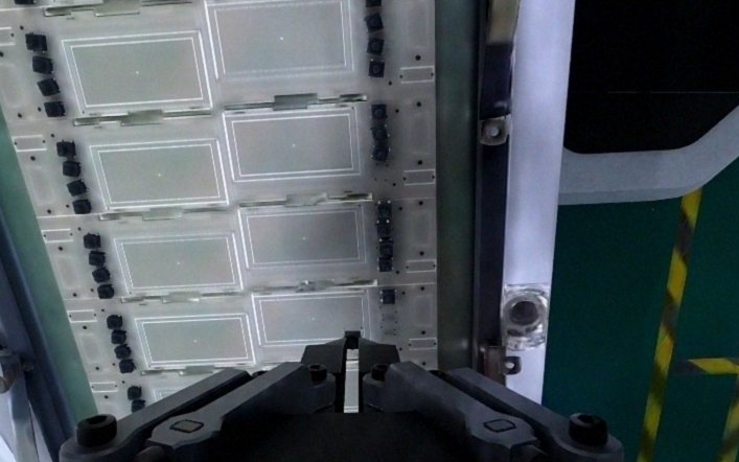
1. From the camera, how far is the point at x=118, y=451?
approx. 7.2 cm
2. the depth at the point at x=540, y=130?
approx. 20.3 cm
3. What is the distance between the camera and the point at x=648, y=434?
approx. 119.9 cm
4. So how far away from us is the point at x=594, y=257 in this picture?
approx. 103.0 cm
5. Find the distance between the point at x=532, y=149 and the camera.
approx. 20.6 cm
